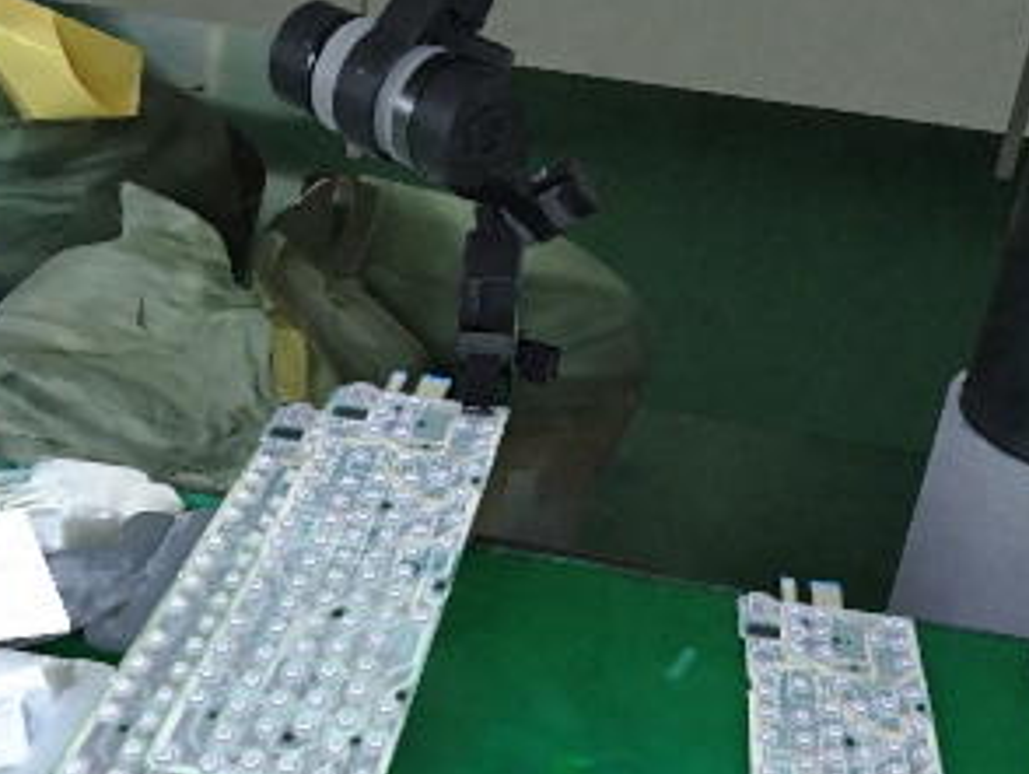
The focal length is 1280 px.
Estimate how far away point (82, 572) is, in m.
0.871
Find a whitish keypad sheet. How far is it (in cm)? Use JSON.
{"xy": [281, 653], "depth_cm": 71.4}
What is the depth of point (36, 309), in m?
1.491
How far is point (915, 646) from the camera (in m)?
0.901
